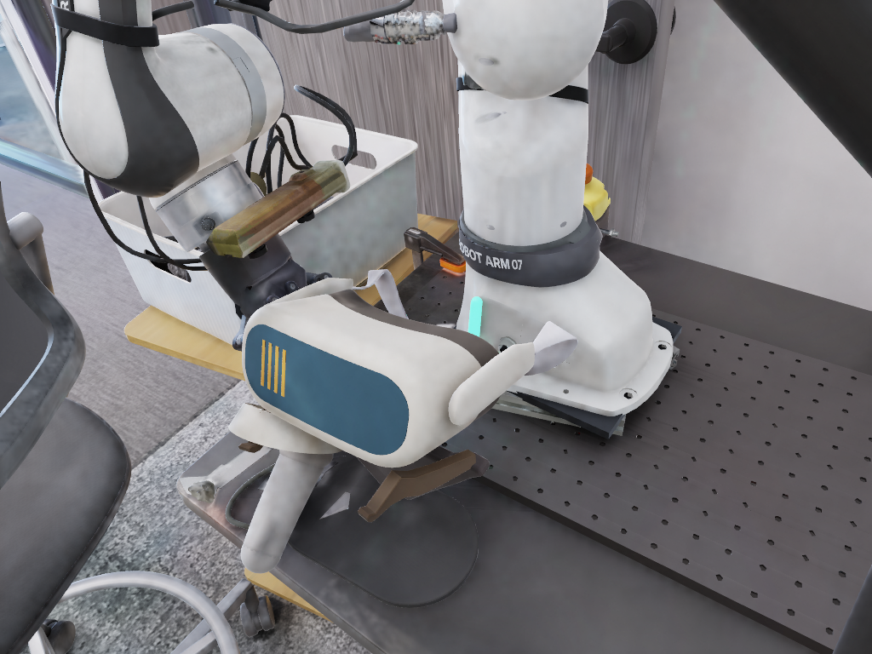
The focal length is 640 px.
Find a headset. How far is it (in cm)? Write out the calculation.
Pixel: (341, 370)
Opposite edges: (247, 324), (495, 403)
Size in pixels = sqrt((495 - 247)^2 + (403 - 324)^2) = 260 px
Actual size ≈ 18.1 cm
Distance = focal length * actual size / size in pixels = 640 * 18.1 / 260 = 44.6 cm
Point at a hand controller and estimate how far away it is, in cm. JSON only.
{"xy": [272, 533], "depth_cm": 50.6}
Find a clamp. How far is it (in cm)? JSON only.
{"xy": [419, 240], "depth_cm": 84.6}
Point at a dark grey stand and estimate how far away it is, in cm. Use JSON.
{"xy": [391, 543], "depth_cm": 54.1}
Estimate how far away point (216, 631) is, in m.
1.001
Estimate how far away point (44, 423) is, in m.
0.515
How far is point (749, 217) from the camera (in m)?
1.153
